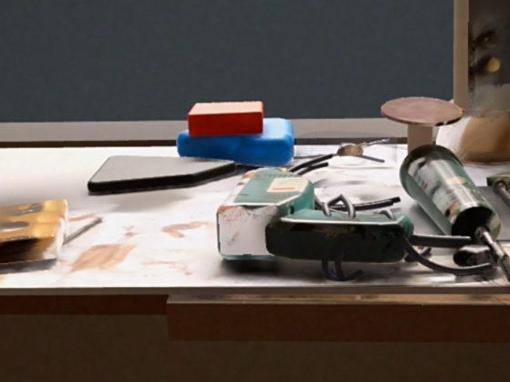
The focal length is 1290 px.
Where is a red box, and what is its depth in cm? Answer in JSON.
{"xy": [249, 111], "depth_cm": 167.8}
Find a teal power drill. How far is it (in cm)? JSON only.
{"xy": [268, 204], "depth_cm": 130.7}
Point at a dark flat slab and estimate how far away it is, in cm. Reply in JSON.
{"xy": [179, 173], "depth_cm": 161.0}
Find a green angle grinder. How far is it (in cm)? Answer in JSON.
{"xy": [448, 184], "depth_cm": 137.4}
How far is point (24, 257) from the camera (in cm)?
133.7
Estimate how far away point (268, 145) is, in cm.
165.5
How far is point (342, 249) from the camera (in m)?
1.27
